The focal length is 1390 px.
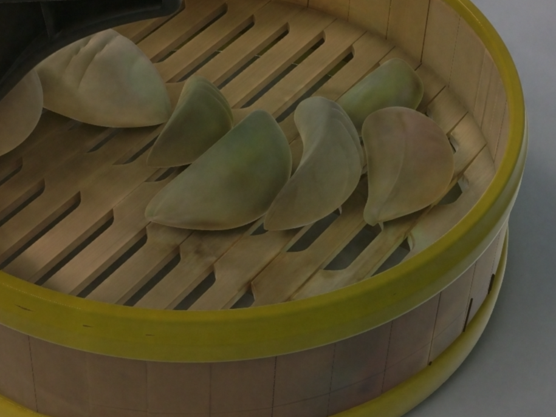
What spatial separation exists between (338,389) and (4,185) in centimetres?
13.9

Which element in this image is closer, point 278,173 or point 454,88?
point 278,173

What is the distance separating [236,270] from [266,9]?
0.475 ft

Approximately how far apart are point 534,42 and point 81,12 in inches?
10.23

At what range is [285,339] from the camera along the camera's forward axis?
38.3 cm

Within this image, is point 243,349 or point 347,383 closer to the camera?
point 243,349

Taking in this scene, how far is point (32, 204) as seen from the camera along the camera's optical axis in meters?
0.463

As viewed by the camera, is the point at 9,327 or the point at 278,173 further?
the point at 278,173

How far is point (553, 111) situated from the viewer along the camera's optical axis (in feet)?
1.817

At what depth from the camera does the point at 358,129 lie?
0.491 meters

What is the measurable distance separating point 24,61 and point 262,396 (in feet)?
0.385

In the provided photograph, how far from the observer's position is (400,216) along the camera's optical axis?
0.459 meters

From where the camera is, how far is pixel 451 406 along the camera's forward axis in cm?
44.2

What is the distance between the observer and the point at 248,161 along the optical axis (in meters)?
0.446

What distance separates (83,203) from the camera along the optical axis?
464 millimetres

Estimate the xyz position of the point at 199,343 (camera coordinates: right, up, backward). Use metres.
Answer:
(-0.022, -0.037, -0.379)

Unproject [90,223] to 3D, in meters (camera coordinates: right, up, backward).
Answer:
(-0.062, -0.005, -0.457)
